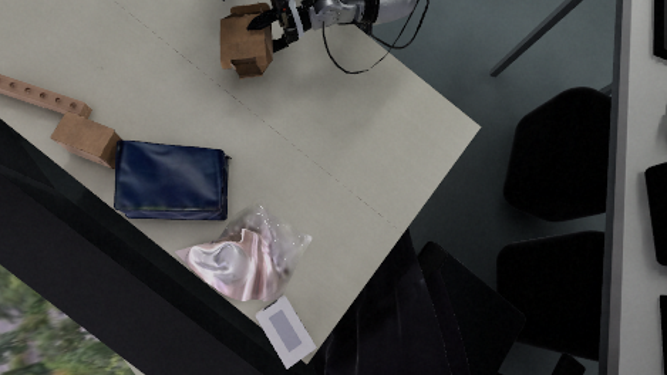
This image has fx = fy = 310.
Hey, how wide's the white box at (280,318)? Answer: about 72 millimetres
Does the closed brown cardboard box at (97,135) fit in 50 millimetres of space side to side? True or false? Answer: false
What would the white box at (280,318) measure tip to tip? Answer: about 127 millimetres
